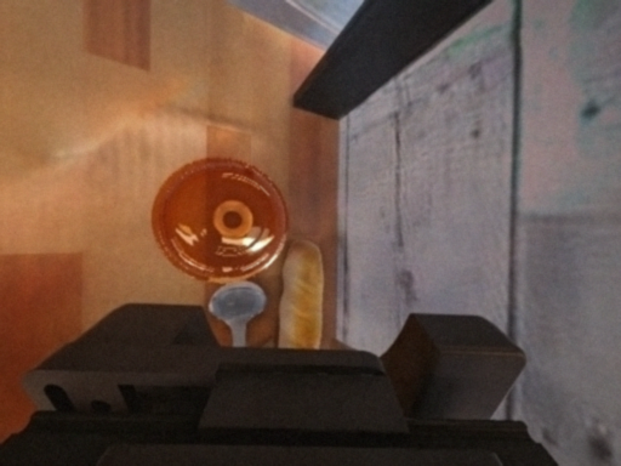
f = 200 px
So how far away from us is the transparent amber lid at pixel 195,228 in this picture?
approx. 120 millimetres
please estimate depth for the grey spoon at pixel 244,296
approx. 144 millimetres
Quick one: depth of pixel 192,75?
approx. 130 millimetres
Tell me which of pixel 284,157 and pixel 476,323 is more distant from the lens.
pixel 284,157
Less than 200 millimetres from the camera: is that where pixel 197,39 is? (yes/no)
yes
How far does the camera sit from pixel 33,181?
approx. 100 millimetres
Let me know the depth of pixel 3,104.
approx. 96 millimetres
Now find how far the grey spoon at pixel 244,296 is from the transparent amber lid at pixel 195,228.
approx. 59 millimetres
